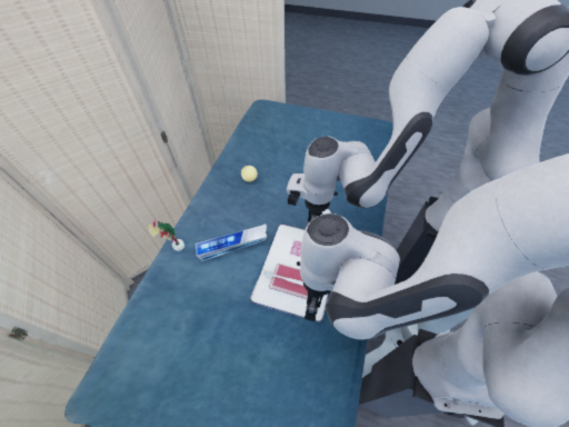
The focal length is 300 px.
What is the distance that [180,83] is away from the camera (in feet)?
4.64

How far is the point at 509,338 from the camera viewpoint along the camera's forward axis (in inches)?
18.32

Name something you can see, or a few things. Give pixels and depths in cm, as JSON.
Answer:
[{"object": "colourful ornament", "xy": [178, 244], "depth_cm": 98.9}, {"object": "white board", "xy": [285, 238], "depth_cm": 101.5}, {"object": "red card case", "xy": [280, 285], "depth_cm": 91.0}]

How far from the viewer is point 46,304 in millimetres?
920

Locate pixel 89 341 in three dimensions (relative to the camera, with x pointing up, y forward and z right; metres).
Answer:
(-0.466, 1.081, -0.709)

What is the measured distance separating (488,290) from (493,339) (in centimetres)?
22.1

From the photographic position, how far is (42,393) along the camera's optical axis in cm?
96.4

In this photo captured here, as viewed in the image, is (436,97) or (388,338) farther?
(388,338)

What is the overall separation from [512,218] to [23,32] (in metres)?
1.12

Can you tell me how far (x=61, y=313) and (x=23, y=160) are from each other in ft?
1.67

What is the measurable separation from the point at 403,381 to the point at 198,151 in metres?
1.45

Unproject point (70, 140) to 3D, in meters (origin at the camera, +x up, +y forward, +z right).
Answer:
(0.246, 1.004, -0.722)

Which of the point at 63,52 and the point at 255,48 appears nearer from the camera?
the point at 63,52

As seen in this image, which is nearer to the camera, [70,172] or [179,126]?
[70,172]

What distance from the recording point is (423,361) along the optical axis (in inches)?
29.15

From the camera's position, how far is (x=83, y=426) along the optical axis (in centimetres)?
126.6

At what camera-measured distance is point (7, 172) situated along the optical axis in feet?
3.12

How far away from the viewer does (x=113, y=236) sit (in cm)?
138.8
